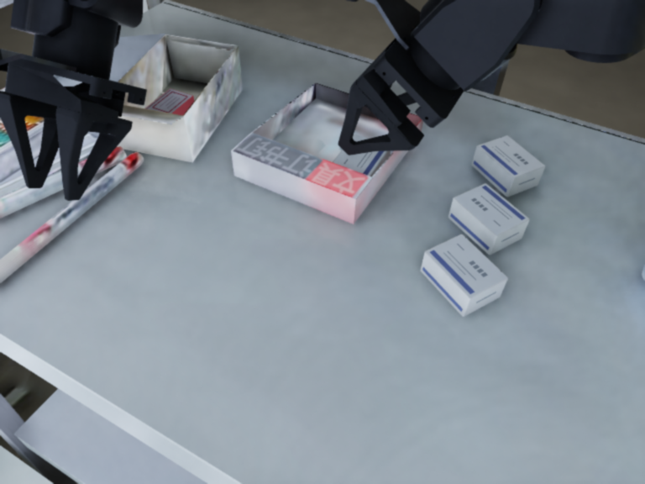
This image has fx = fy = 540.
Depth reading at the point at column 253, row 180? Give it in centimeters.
~50.9 cm
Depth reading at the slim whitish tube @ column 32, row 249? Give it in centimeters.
~43.9 cm
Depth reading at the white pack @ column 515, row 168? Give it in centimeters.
~49.8 cm
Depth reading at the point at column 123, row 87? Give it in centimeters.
~41.7 cm
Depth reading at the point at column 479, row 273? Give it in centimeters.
~41.2 cm
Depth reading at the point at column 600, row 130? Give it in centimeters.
~58.3 cm
